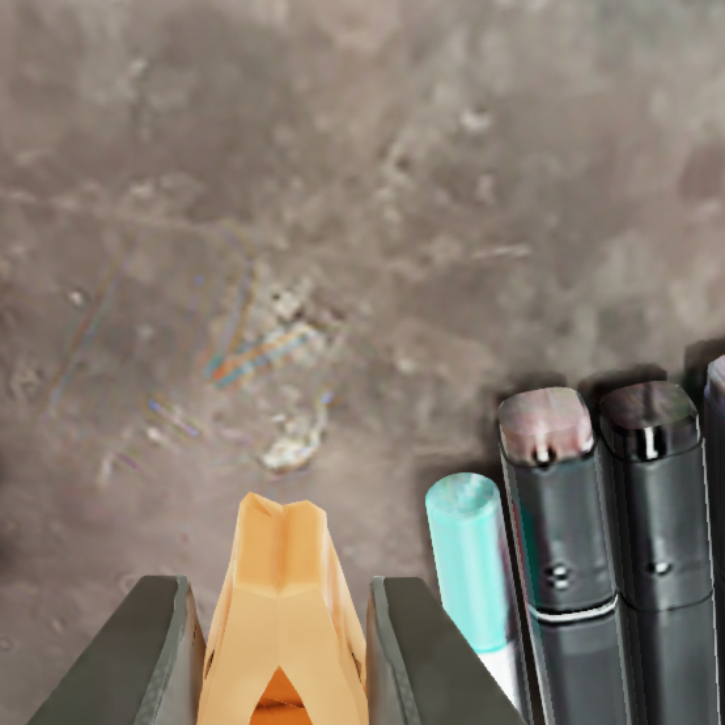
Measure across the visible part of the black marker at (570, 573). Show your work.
Real size ≈ 1.5 cm
Opposite edges: (521, 580), (613, 567)
Size in the image = √((613 - 521)² + (580 - 567)²) = 93 px
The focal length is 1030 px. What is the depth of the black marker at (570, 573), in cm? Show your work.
Distance from the camera = focal length × real size / size in the image = 1030 × 1.5 / 93 = 16.6 cm
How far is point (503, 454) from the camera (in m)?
0.159
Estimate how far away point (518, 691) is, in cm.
18.4
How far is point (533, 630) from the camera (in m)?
0.176
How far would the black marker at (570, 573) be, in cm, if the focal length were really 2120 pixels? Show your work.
Distance from the camera = focal length × real size / size in the image = 2120 × 1.5 / 93 = 34.2 cm
